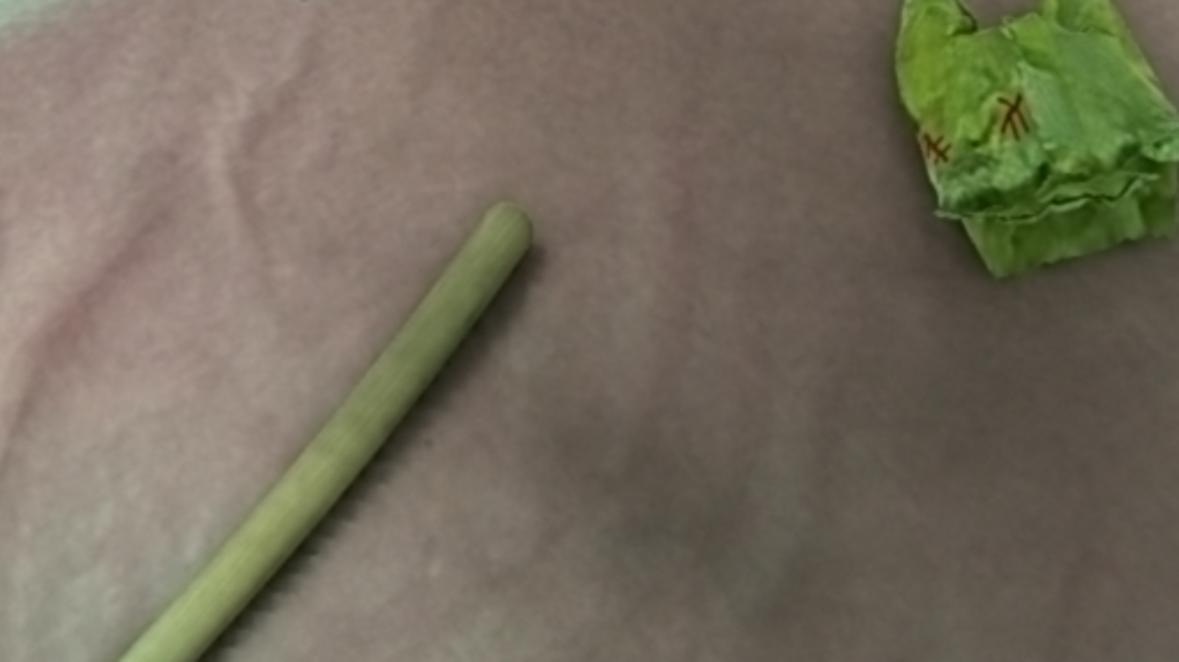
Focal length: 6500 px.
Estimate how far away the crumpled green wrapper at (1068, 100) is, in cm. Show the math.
Actual size ~ 7.7 cm
Opposite edges: (918, 142), (1155, 77)
Apparent size = sqrt((1155 - 918)**2 + (142 - 77)**2) = 246 px
Depth = focal length * actual size / apparent size = 6500 * 7.7 / 246 = 203.5 cm
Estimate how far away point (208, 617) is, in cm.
178.5
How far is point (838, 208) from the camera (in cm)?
191.6
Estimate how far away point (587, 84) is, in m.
1.938
